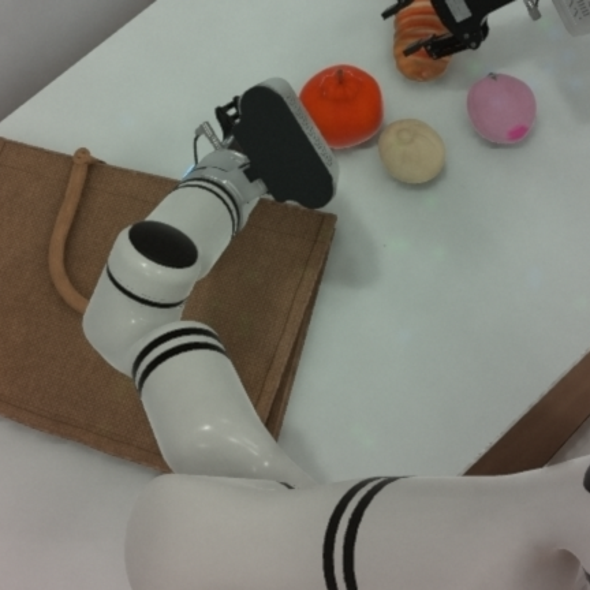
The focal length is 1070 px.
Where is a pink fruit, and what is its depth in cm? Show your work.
Pixel: (492, 103)
Edge pixels: (501, 73), (501, 143)
Apparent size = 143 - 73 = 70 px
Physical size ≈ 6.6 cm
Depth = focal length * physical size / apparent size = 1070 * 6.6 / 70 = 100.9 cm
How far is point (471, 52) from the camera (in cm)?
109.1
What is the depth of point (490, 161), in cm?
104.4
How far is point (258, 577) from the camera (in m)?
0.482
